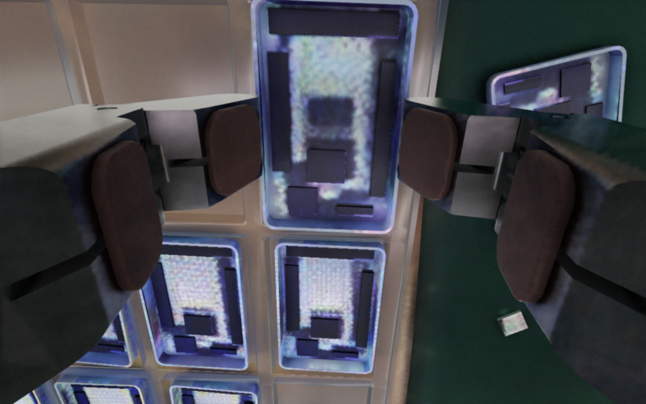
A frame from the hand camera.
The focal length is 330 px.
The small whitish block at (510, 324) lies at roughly 24 cm from the camera.
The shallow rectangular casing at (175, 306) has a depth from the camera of 22 cm.
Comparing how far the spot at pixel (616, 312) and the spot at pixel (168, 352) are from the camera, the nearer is the spot at pixel (616, 312).
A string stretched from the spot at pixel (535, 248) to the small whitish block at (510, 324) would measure 21 cm.
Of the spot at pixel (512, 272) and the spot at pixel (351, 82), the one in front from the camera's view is the spot at pixel (512, 272).
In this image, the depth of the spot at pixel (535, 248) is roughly 6 cm.
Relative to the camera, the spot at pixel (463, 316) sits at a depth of 24 cm.
